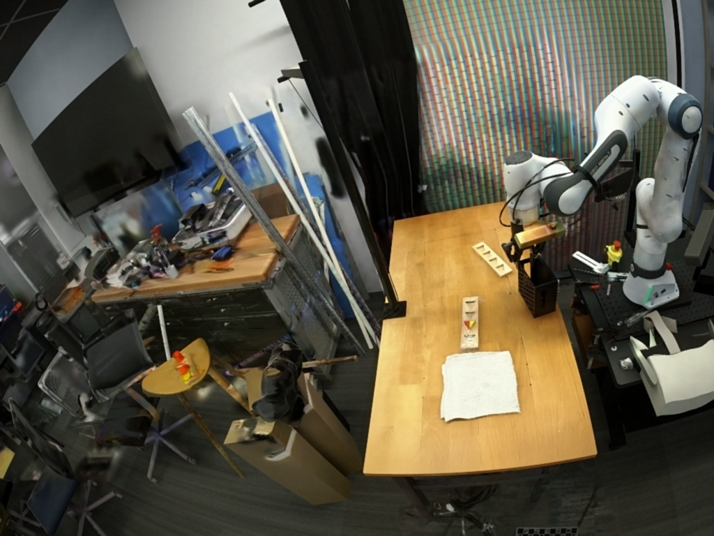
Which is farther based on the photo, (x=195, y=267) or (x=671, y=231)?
(x=195, y=267)

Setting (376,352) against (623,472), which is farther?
(376,352)

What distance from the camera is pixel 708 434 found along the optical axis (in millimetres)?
1021

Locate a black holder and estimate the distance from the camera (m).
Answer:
(542, 289), 0.951 m

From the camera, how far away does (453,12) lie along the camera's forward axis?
49.00 inches

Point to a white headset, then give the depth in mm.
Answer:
(692, 365), 661 mm

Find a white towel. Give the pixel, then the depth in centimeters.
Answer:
(484, 382), 91.7 centimeters

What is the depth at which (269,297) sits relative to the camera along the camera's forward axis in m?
1.683

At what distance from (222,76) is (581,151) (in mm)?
2034

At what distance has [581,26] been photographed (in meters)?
1.141

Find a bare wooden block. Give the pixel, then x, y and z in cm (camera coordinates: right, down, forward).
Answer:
(489, 255), at (50.7, -4.7, 130.8)

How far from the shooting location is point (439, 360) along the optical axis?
1035 millimetres

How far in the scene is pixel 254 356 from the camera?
6.790 feet

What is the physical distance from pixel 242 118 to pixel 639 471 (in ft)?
8.959

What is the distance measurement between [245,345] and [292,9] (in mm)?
1812

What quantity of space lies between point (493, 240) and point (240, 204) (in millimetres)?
1369

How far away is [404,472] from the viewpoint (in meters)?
0.797

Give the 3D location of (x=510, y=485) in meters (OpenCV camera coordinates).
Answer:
(0.705, 1.001, 1.342)

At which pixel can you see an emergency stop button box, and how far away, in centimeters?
(616,250), 111.6 centimeters

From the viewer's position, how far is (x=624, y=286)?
3.313ft

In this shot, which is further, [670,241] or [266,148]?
[266,148]

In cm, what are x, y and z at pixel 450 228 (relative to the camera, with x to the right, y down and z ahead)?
(40.8, -17.3, 153.4)
